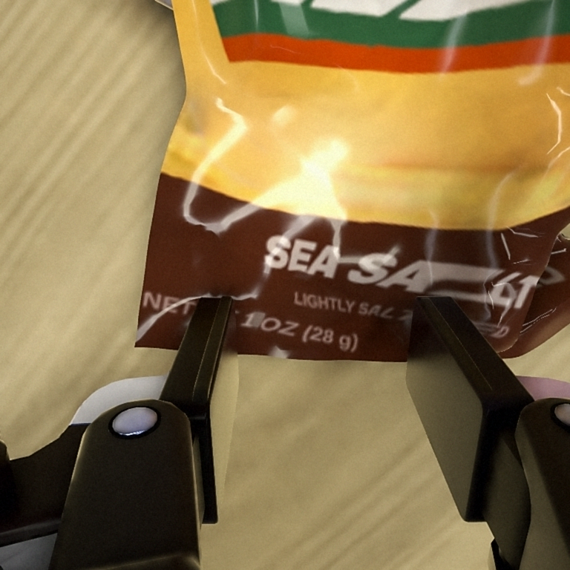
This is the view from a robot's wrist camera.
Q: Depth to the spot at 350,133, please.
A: About 99 millimetres
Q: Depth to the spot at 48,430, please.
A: About 142 millimetres
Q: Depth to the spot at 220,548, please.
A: About 154 millimetres
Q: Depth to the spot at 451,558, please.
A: About 155 millimetres
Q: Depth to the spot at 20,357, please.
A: About 136 millimetres
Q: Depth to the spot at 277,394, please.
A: About 139 millimetres
